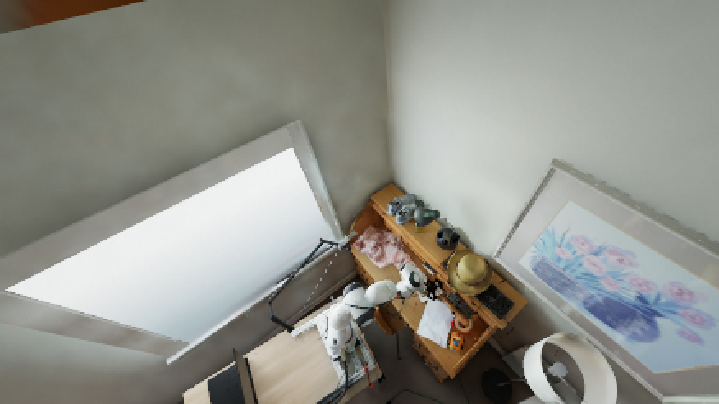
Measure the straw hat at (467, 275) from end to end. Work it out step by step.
True size ≈ 25.8 cm
Edge pixels: (460, 292), (478, 254)
Size in pixels = √((478 − 460)² + (292 − 254)²) = 42 px
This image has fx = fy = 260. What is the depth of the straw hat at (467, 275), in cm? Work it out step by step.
Depth = focal length × true size ÷ size in pixels = 260 × 25.8 ÷ 42 = 159.7 cm
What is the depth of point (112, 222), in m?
1.070
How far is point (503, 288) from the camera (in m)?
1.579
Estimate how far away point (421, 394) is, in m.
2.186
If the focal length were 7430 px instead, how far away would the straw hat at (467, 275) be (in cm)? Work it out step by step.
Depth = focal length × true size ÷ size in pixels = 7430 × 25.8 ÷ 42 = 4564.1 cm
